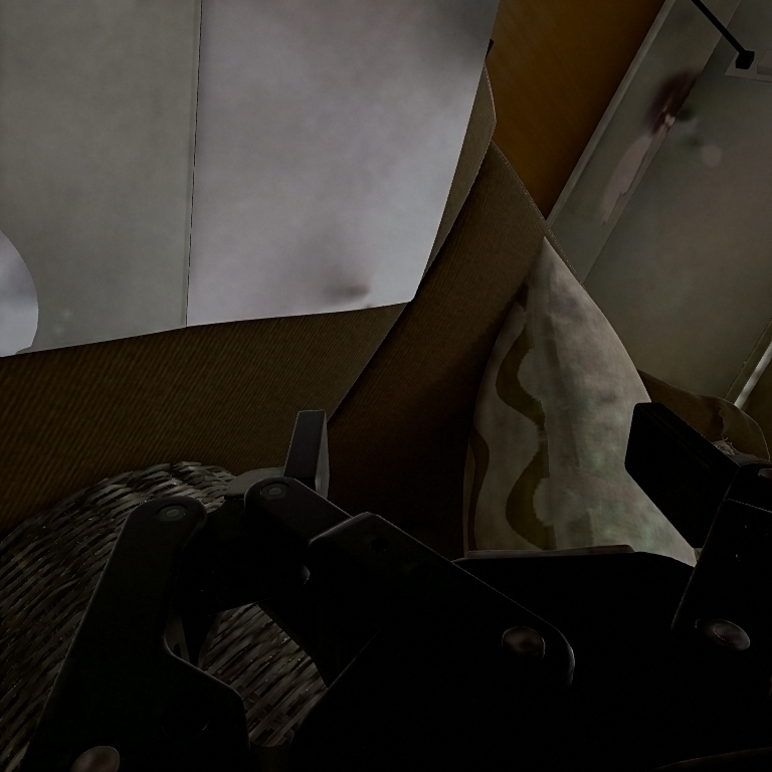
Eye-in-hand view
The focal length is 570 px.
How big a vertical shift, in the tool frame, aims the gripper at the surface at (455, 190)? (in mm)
50 mm up
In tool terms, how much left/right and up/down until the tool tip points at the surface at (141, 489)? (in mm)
145 mm left, 82 mm down
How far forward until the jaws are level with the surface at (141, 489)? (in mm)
95 mm
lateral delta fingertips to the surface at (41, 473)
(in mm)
178 mm left
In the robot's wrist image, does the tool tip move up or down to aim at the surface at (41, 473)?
Down
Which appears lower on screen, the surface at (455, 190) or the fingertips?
The fingertips
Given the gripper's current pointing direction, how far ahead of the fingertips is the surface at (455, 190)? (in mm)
257 mm
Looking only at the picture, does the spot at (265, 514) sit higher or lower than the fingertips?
Lower
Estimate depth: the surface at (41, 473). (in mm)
254 mm
